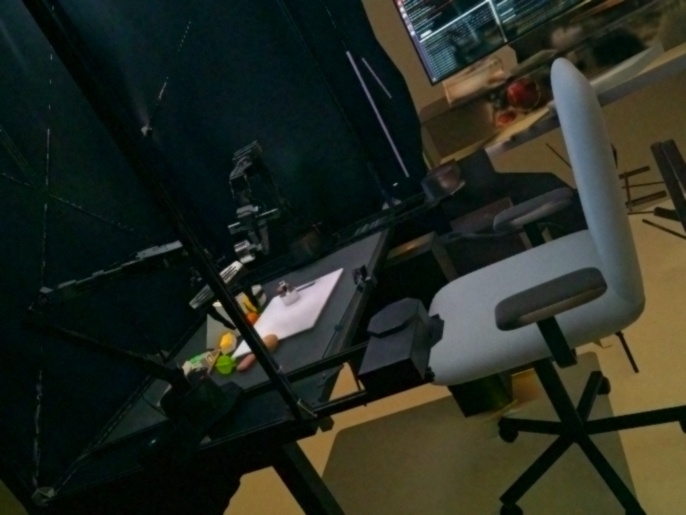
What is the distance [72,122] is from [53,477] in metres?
1.156

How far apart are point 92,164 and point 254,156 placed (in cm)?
56.4

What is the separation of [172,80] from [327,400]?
4.862ft

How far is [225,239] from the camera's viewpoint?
2.435 meters

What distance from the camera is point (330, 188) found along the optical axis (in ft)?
7.414

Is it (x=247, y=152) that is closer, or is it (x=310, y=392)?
(x=310, y=392)

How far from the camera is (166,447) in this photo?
1197 millimetres

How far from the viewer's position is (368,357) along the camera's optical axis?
1081 mm

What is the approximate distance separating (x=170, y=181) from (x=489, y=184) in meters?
1.243

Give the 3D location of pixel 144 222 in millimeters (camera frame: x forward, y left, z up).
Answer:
(2162, 713, 126)

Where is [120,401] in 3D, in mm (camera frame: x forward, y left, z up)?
(1763, 652, -422)

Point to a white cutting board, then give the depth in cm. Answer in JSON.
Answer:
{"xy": [296, 316], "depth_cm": 169.7}

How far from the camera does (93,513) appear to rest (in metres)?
1.448

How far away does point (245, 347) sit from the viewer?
1688 mm

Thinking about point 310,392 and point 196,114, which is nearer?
point 310,392

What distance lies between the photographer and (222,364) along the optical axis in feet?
5.210

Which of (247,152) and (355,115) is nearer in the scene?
(247,152)

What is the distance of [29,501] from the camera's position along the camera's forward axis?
141.8cm
